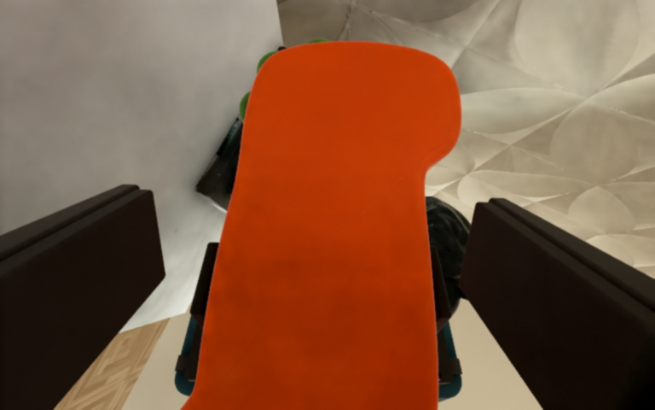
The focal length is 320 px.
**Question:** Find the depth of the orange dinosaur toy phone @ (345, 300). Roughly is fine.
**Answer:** Roughly 9 centimeters.

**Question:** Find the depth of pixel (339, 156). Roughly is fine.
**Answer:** Roughly 9 centimeters.

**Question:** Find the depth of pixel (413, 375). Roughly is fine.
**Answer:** Roughly 8 centimeters.

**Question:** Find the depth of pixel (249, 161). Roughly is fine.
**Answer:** Roughly 9 centimeters.

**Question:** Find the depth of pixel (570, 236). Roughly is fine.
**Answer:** Roughly 5 centimeters.

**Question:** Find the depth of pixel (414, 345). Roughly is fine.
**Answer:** Roughly 9 centimeters.

